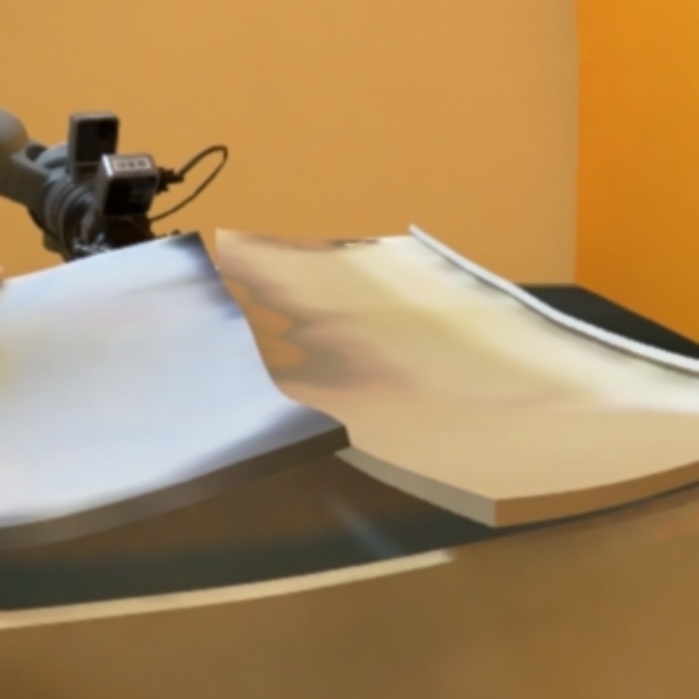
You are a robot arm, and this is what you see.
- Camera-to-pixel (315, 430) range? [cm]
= 9.7
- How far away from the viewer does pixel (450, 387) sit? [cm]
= 18.7
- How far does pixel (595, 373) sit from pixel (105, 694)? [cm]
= 16.6
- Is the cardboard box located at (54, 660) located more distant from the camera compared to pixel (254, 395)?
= No
